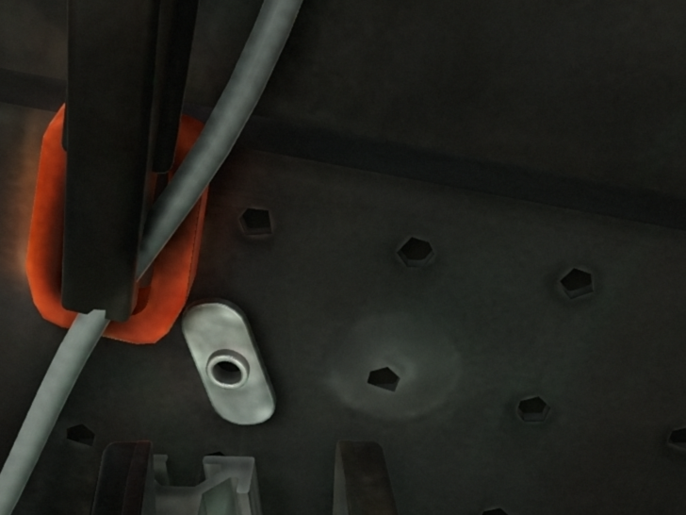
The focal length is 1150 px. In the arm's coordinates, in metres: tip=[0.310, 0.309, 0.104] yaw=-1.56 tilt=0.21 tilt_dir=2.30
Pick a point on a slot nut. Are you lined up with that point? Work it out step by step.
Slot nut: pixel (222, 337)
Going straight down, the gripper lands at: (274, 368)
Gap right in the picture ~ -0.009 m
Gap up in the picture ~ 0.007 m
Picture right, in the arm's axes = (cos(yaw), sin(yaw)) = (cos(-1.56), sin(-1.56)) = (0.011, -1.000)
Picture up, in the arm's axes = (-sin(yaw), cos(yaw)) = (1.000, 0.011)
Move = gap right * picture right + gap up * picture up = -0.009 * (0.011, -1.000) + 0.007 * (1.000, 0.011) = (0.007, 0.009) m
Goal = tip + move = (0.310, 0.309) + (0.007, 0.009) = (0.317, 0.318) m
Distance to move = sqrt(0.007**2 + 0.009**2) = 0.011 m
Lined up (within 0.02 m)? 0.011 < 0.02, so yes
